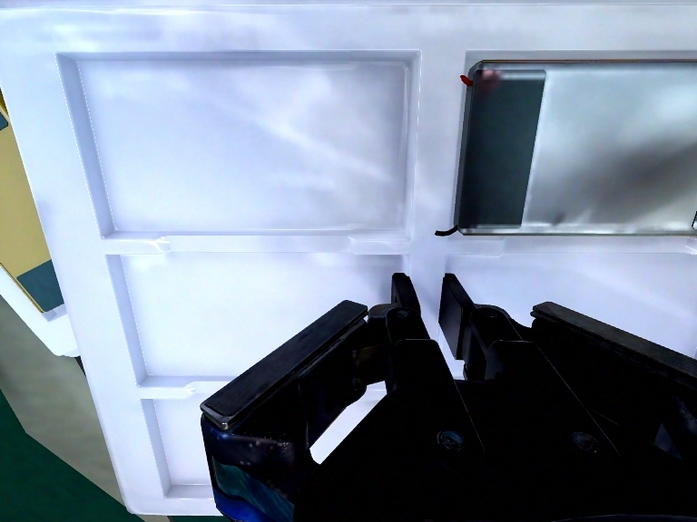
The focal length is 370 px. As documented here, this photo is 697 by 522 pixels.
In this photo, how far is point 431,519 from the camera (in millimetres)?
62

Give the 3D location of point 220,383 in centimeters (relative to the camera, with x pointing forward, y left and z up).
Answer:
(18.6, 6.5, -6.2)

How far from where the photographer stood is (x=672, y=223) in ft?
0.485

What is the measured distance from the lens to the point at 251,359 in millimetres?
185

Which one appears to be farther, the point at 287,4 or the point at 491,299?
the point at 491,299

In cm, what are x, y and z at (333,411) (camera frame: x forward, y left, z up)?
(11.4, 0.5, -4.7)

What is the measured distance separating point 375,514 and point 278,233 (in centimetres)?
11.7

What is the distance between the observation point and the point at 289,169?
0.501 ft

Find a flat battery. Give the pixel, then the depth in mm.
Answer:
(581, 132), 137 mm

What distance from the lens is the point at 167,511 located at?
21.2 cm

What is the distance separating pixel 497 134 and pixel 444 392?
0.326 feet

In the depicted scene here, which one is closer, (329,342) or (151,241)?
(329,342)

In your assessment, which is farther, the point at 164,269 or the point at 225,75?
the point at 164,269

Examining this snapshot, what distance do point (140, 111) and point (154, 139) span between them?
0.011 metres

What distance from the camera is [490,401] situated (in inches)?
3.50

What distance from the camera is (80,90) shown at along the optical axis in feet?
0.466

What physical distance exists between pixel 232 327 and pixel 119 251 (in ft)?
0.194

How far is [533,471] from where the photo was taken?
0.071 m
